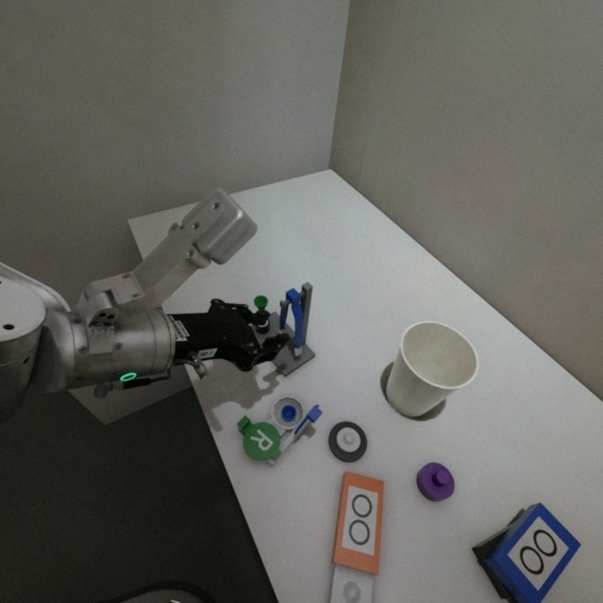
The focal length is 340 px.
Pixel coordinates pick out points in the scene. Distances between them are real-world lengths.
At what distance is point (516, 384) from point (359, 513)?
303mm

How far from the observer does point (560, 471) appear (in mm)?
413

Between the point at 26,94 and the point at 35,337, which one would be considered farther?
the point at 26,94

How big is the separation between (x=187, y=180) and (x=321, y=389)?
50.3cm

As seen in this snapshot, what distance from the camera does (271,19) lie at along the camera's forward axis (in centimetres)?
56.5

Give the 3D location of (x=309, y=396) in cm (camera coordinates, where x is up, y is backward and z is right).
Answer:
(-13.0, -45.6, 1.1)

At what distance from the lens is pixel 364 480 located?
37.5 cm

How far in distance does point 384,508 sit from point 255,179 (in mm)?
671

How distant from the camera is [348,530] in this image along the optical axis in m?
0.344

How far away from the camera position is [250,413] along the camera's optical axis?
43.7 centimetres

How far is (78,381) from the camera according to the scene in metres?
0.233

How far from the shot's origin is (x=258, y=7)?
0.543m

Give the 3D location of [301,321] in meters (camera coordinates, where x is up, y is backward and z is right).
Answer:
(-0.025, -0.420, 0.000)

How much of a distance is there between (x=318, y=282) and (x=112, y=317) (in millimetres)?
399

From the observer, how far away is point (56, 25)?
0.445 m

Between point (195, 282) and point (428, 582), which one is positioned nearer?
point (428, 582)

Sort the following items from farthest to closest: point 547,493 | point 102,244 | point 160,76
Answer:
1. point 102,244
2. point 160,76
3. point 547,493
